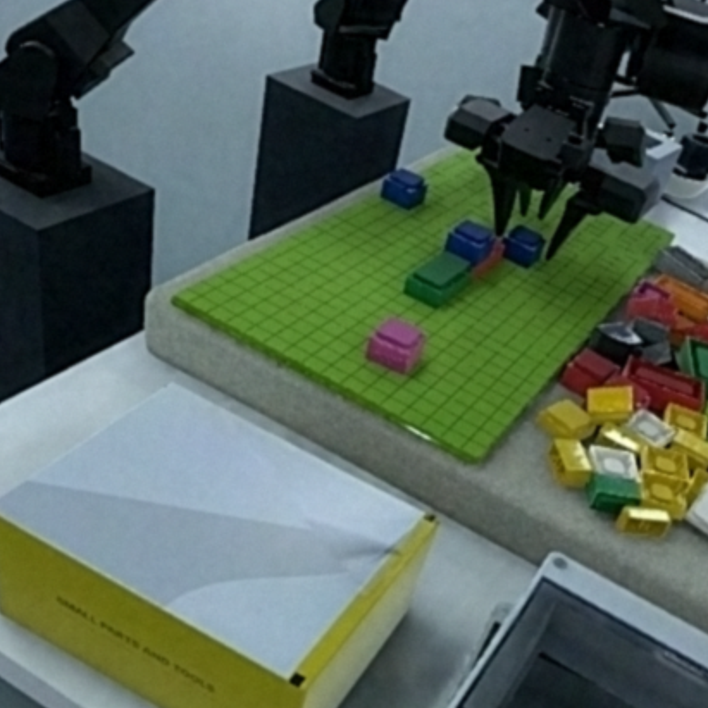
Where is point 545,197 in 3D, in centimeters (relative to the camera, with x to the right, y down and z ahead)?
(19.2, -15.2, 89.1)

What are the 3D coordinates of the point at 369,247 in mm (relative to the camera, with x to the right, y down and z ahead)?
(18, -89, 794)

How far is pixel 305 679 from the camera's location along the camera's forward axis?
39.5cm

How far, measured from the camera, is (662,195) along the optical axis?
3.999 feet

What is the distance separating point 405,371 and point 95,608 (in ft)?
0.922

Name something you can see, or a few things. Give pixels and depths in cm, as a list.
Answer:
- cardboard box (185, 562): 44.1 cm

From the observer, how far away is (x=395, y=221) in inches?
33.29

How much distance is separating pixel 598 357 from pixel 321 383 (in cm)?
22.2

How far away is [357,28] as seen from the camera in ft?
4.031

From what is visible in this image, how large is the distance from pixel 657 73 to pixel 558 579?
1.465 ft

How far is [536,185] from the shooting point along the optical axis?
72.4 centimetres

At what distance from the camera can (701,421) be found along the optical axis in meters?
0.669

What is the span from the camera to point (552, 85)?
0.739 metres

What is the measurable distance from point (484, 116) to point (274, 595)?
1.650 feet

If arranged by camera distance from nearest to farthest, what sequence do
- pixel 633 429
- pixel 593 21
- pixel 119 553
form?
pixel 119 553 → pixel 633 429 → pixel 593 21

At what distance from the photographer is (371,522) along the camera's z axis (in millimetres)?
484

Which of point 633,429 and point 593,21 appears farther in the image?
point 593,21

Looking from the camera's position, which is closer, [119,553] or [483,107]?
[119,553]
